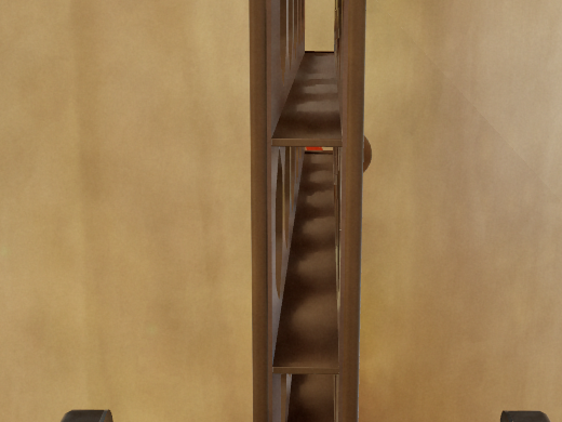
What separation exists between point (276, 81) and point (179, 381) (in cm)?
28.2

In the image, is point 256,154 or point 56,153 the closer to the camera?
point 256,154

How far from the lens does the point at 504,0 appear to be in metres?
0.363

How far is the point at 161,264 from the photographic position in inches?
15.51

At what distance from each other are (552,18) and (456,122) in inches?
2.14

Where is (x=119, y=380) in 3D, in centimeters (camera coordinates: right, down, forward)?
(-7.0, 7.3, 40.7)

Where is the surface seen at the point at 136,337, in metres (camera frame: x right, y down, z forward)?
(-0.062, 0.054, 0.402)

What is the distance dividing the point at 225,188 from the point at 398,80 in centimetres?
8.3

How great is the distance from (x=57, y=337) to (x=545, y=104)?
0.226m

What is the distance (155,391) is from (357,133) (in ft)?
0.975

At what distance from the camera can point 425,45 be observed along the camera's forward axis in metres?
0.368

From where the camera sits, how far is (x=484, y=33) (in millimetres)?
366

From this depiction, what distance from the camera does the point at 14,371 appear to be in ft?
1.339

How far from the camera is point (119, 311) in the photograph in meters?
0.400

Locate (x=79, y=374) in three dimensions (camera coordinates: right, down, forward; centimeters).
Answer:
(-8.7, 7.1, 40.7)

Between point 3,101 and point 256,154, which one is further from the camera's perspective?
point 3,101

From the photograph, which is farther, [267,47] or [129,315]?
[129,315]

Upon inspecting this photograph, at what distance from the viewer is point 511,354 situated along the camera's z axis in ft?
1.300

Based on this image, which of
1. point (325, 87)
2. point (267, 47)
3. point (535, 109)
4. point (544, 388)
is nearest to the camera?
point (267, 47)

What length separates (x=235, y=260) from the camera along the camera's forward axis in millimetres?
392

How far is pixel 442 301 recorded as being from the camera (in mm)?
392

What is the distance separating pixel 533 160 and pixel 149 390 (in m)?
0.190

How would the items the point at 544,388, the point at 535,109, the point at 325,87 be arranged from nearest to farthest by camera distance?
the point at 325,87, the point at 535,109, the point at 544,388
